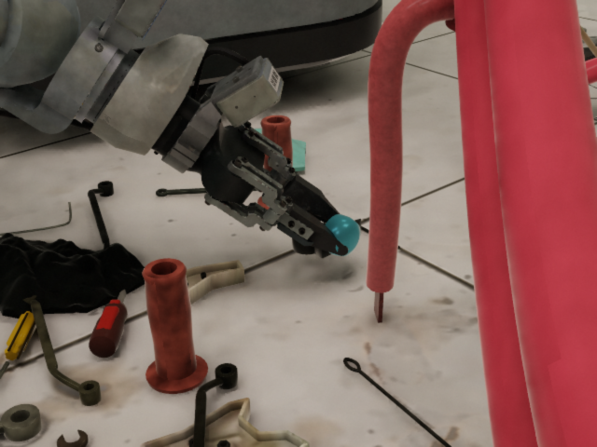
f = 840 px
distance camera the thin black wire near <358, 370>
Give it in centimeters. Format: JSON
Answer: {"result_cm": 58.0}
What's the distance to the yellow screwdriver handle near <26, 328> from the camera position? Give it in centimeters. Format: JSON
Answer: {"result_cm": 62.2}
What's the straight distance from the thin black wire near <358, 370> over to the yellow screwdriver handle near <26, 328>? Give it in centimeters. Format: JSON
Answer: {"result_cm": 24.7}
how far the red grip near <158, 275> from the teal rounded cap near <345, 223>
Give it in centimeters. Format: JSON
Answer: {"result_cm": 17.7}
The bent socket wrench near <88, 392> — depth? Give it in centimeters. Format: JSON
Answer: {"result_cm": 55.4}
